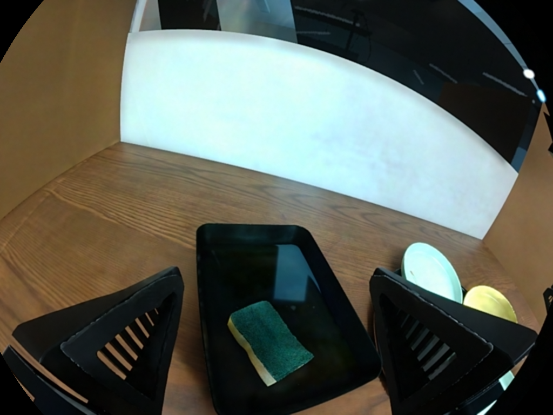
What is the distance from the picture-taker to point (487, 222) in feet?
2.150

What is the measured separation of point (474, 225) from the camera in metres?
0.667

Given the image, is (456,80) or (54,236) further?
(456,80)

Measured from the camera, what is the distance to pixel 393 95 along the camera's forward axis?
46.8cm

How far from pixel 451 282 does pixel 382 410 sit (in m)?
0.342

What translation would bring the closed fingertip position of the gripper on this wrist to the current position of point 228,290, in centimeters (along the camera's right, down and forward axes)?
(-6.4, 7.6, 17.0)

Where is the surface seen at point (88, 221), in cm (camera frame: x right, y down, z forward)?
(-33.7, 2.5, 28.2)

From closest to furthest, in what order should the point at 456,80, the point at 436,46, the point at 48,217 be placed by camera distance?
the point at 48,217, the point at 436,46, the point at 456,80

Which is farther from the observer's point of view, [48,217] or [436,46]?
[436,46]

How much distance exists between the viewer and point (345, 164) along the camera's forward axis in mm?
587

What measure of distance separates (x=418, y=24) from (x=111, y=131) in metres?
0.998

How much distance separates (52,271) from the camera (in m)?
0.180

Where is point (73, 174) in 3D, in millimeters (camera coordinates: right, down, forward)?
(-516, -84, 367)

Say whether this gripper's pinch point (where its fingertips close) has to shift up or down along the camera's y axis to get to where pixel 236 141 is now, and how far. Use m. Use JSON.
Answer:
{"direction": "up", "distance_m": 0.219}

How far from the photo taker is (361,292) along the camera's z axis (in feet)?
1.061

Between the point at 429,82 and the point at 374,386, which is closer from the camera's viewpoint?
the point at 374,386

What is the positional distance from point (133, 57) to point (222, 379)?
0.780m

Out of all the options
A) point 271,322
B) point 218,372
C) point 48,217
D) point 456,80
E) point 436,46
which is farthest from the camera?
point 456,80

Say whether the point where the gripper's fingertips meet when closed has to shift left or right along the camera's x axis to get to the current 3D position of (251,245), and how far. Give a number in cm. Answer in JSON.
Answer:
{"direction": "left", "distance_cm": 4.1}

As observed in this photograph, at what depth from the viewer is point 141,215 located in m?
0.339

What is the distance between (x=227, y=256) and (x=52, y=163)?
1.667 feet

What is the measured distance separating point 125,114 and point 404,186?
36.91 inches

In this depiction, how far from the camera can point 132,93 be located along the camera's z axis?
0.495m

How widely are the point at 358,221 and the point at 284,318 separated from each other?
1.152ft

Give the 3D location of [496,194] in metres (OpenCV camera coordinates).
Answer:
(0.947, -0.055, 0.578)

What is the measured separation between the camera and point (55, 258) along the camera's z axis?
0.198 m

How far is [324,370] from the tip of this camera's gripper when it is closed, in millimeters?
194
